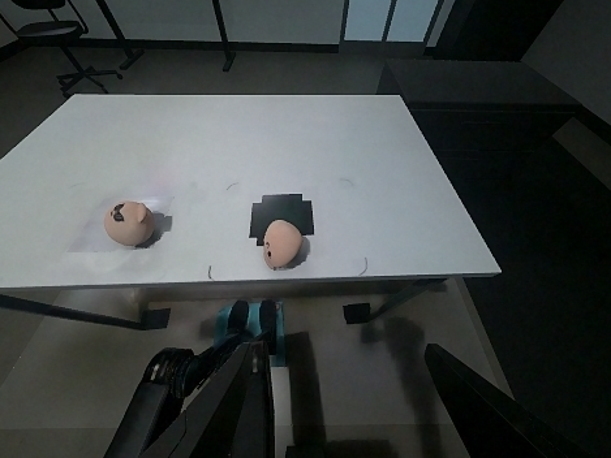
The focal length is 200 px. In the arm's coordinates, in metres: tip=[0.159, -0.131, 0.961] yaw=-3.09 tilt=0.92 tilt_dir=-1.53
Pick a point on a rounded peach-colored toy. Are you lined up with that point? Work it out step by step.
Rounded peach-colored toy: at (287, 238)
Spot straight below the gripper: (304, 362)
Gap right in the picture ≈ -0.045 m
Gap up in the picture ≈ 0.190 m
Picture right, in the arm's axes = (cos(yaw), sin(yaw)) = (cos(-3.09), sin(-3.09)) = (-0.999, -0.052)
Picture up, in the arm's axes = (-sin(yaw), cos(yaw)) = (0.052, -0.999)
Move = gap right * picture right + gap up * picture up = -0.045 * (-0.999, -0.052) + 0.190 * (0.052, -0.999) = (0.055, -0.187) m
Goal = tip + move = (0.159, -0.131) + (0.055, -0.187) = (0.214, -0.318) m
Distance to move = sqrt(0.055^2 + (-0.187)^2) = 0.195 m
Lined up (within 0.02 m)? 0.195 >= 0.02, so no
